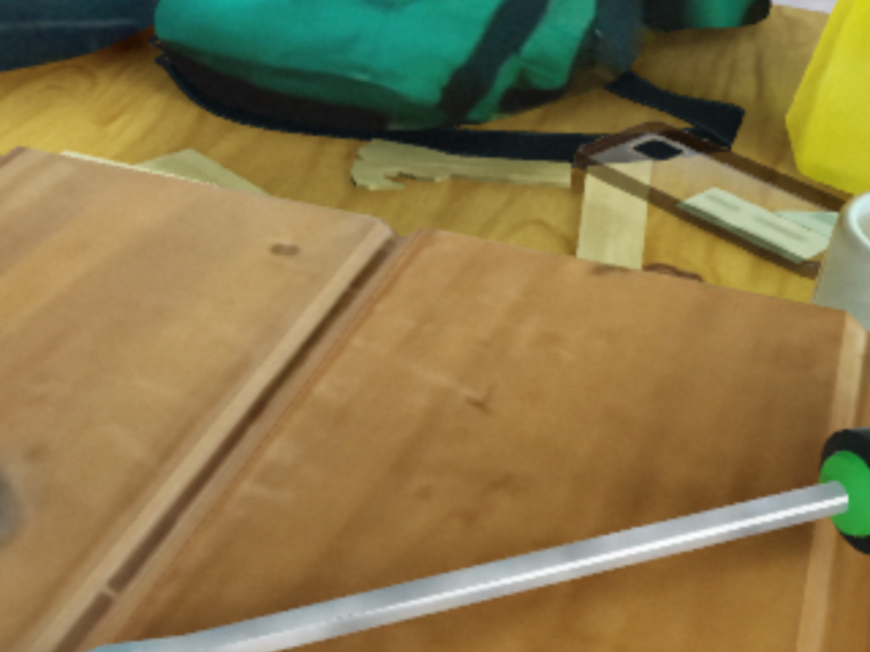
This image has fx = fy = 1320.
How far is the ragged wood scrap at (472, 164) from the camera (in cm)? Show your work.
Actual span: about 12.7 cm
Edges: (354, 164), (570, 164)
Span in the image = 570 - 354 = 216 px
Depth = focal length * actual span / span in the image = 1320 * 12.7 / 216 = 77.6 cm
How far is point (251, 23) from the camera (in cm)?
79.9
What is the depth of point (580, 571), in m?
0.229
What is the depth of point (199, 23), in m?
0.816
